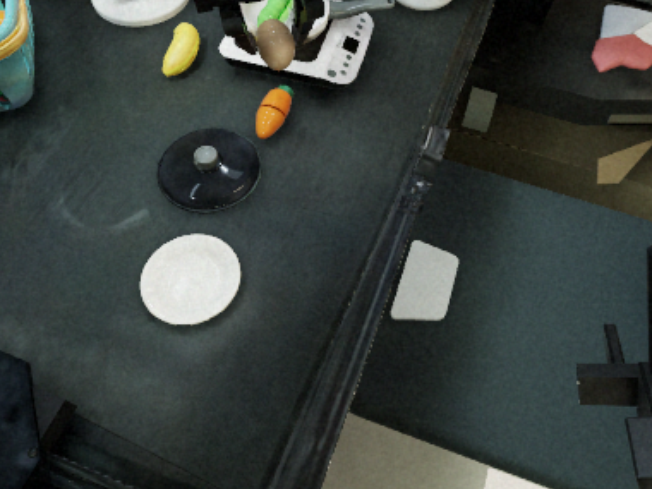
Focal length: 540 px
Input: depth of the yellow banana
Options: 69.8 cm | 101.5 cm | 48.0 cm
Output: 69.8 cm
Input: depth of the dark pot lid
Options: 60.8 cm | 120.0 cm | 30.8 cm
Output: 60.8 cm
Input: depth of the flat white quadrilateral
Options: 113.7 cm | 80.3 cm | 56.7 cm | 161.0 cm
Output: 80.3 cm
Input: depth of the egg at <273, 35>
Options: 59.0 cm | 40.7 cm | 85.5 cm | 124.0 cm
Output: 59.0 cm
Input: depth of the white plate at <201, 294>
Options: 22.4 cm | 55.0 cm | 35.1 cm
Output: 55.0 cm
